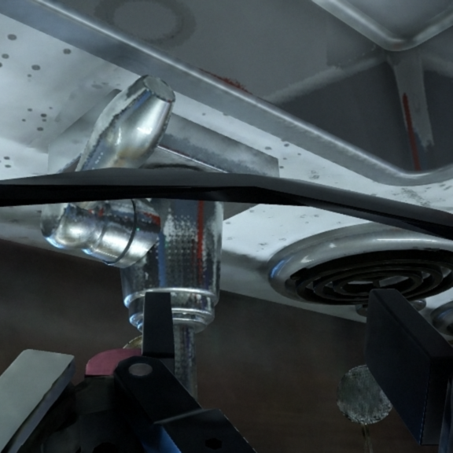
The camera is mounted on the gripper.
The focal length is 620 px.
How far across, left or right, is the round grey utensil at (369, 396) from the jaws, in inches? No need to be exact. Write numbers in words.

Right by five inches

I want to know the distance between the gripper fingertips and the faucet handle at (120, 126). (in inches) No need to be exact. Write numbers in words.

Three inches

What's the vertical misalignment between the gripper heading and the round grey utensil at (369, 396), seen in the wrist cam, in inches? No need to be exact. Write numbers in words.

Down by seven inches

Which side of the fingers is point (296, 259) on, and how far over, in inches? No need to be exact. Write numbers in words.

Right by two inches

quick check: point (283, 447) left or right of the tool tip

Right

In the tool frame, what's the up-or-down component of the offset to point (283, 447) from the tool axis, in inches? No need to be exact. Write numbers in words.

Down by nine inches

